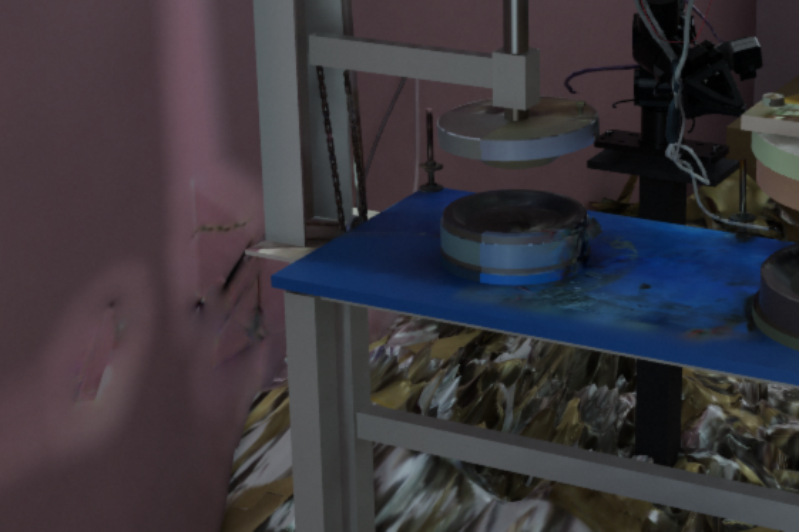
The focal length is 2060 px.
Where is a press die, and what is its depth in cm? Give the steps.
Location: (477, 121)
Edges: (437, 137), (599, 128)
Apparent size = √((599 − 437)² + (137 − 128)²) = 162 px
Real size ≈ 21.2 cm
Depth = focal length × real size ÷ apparent size = 2060 × 21.2 ÷ 162 = 269.6 cm
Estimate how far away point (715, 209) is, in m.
4.335
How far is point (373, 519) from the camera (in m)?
3.107
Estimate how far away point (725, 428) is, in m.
3.359
